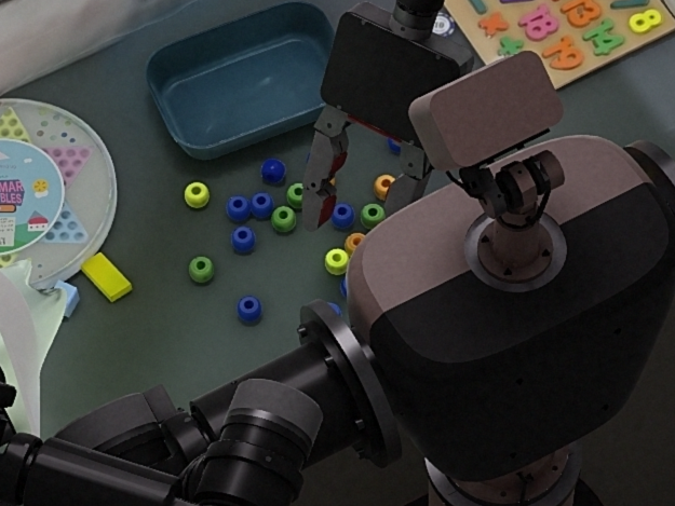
How distant is the blue storage box at <261, 84> from the yellow block at <115, 278>? Answer in m. 0.32
Nearer to camera: the blue storage box at <261, 84>, or the point at <373, 505>? blue storage box at <261, 84>
What's the spatial distance between the point at <91, 474> and the point at <373, 505>? Answer in m. 1.59
